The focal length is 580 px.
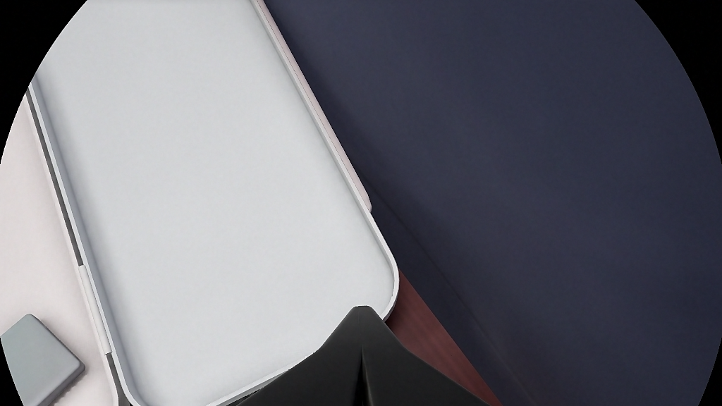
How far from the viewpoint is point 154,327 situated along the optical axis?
0.185m

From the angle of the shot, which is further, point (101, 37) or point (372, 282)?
point (101, 37)

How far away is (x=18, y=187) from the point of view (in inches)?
8.24

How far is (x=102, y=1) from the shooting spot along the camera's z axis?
0.236m

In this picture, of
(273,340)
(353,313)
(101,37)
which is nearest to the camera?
(353,313)

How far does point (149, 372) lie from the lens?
180 mm

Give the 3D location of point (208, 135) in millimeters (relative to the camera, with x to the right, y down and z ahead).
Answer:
(-56, -25, 211)

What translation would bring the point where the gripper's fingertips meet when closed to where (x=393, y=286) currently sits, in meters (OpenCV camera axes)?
(0.010, -0.002, 0.053)

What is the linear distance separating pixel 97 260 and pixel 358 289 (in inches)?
3.45

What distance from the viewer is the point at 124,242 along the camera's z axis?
0.645ft

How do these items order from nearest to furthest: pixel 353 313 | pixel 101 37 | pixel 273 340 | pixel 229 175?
pixel 353 313 → pixel 273 340 → pixel 229 175 → pixel 101 37

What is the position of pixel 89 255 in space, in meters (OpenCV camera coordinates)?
(-0.089, 0.017, 0.189)

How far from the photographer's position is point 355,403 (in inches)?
3.05

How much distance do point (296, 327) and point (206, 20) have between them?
128 mm

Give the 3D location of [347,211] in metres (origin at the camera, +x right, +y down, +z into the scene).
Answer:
(-0.005, 0.003, 0.198)

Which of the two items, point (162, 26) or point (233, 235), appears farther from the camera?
point (162, 26)

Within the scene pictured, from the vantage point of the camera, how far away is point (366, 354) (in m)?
0.092

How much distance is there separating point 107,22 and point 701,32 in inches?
9.94

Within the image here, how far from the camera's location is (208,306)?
7.37 inches

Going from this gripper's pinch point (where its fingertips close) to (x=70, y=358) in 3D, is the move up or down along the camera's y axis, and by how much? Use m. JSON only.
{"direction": "down", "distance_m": 0.019}

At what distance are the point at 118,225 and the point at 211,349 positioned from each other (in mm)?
55

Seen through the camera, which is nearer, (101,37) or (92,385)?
(92,385)

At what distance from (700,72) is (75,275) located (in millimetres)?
213

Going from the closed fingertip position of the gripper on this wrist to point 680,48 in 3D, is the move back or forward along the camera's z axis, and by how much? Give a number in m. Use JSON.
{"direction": "back", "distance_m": 0.117}

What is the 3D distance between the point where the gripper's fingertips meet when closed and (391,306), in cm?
4.5

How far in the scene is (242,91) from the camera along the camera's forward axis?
0.715 ft

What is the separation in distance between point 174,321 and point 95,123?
0.083 meters
